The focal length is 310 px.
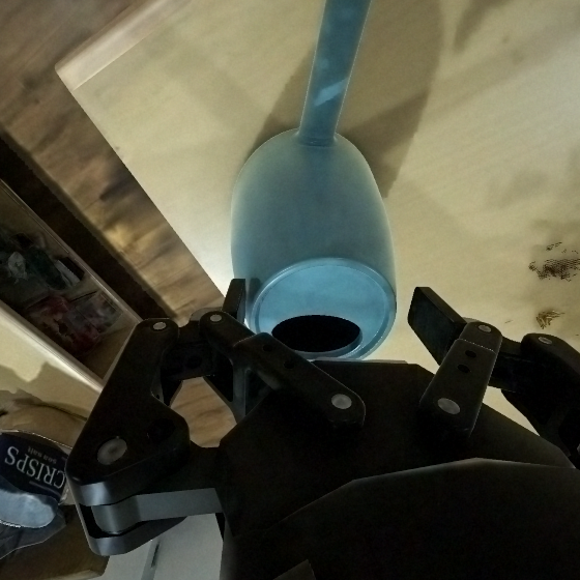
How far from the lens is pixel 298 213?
0.530 ft

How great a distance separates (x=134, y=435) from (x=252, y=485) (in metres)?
0.028

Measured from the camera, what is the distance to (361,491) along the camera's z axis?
0.135ft

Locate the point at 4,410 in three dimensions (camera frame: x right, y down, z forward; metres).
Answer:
(-0.869, 0.364, 0.929)

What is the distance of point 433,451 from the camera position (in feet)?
0.237

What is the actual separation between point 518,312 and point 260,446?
43.0 centimetres

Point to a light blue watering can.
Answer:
(328, 280)

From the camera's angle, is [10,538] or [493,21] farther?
[10,538]

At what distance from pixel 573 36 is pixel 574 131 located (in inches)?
2.88

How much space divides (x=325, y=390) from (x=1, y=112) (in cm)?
128.3

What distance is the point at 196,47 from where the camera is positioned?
0.232 metres

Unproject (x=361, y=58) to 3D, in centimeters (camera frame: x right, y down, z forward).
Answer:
(5.6, -18.1, 24.0)

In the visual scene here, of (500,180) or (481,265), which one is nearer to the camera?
(500,180)

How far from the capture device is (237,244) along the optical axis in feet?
0.638

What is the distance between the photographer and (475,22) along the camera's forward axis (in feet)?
0.757

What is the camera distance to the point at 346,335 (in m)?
0.220

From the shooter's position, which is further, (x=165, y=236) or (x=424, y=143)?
(x=165, y=236)

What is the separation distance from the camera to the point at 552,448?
0.251 ft
